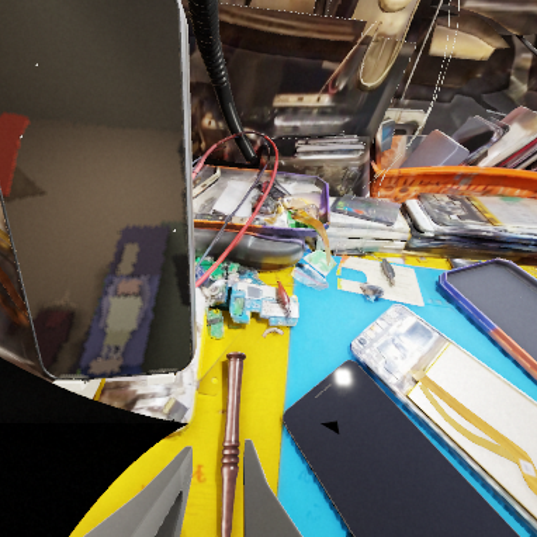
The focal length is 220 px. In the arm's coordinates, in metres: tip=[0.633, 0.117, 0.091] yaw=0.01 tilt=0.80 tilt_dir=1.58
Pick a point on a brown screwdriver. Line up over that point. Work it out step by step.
Brown screwdriver: at (231, 443)
Where the gripper would land: (228, 458)
Error right in the image ~ 0.001 m
Error up in the image ~ 0.008 m
Image right, in the arm's axes = (cos(yaw), sin(yaw)) = (cos(0.01), sin(0.01)) = (1.000, 0.010)
Image up, in the arm's axes = (-sin(yaw), cos(yaw)) = (-0.010, 1.000)
Move = error right * image right + error up * image up = 0.001 * (1.000, 0.010) + 0.008 * (-0.010, 1.000) = (0.001, 0.008) m
New position = tip + move = (0.633, 0.117) + (0.001, 0.008) = (0.634, 0.125) m
Length of the move = sqrt(0.001**2 + 0.008**2) = 0.008 m
Already lined up (within 0.02 m)? 0.008 < 0.02, so yes
